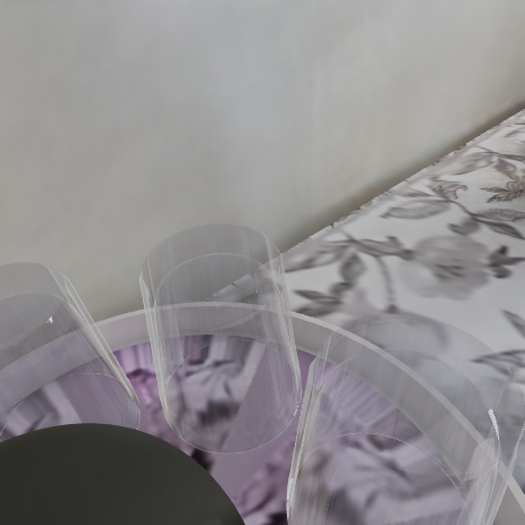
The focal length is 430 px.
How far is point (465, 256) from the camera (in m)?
0.316
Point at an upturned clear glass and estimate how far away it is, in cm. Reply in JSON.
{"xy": [439, 468], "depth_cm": 10.8}
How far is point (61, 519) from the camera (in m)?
0.093
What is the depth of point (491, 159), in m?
0.426
